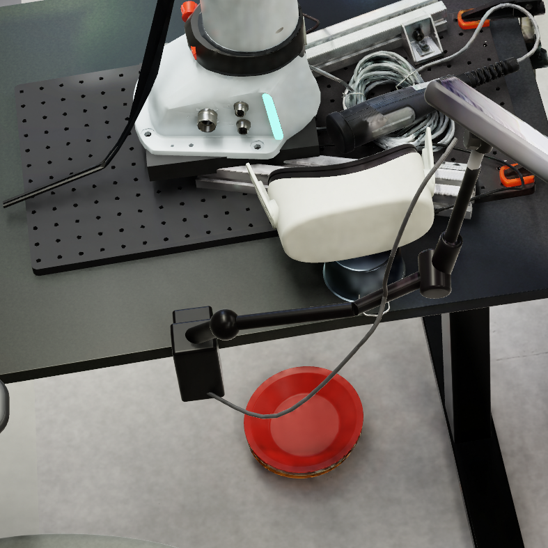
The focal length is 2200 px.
1. From the camera's point of view, how much farther is point 398,329 than the white vr headset at pixel 368,224 in cm?
Approximately 94 centimetres.
2. Estimate the distance between the camera and point 113,180. I need it in cm.
Around 265 centimetres.
3. How far is the white vr headset at pixel 368,224 from the grey cable at pixel 406,73 in cm?
Straight line: 32 centimetres.
4. Find the depth of point 318,468. I need it in cm.
Point 318,468 sits about 318 centimetres away.
5. What's the camera depth reading for point 126,230 in cm?
260 centimetres, roughly.
6. So how far away from us is the black cylinder at pixel 355,125 in this picture in cm?
The depth is 260 centimetres.
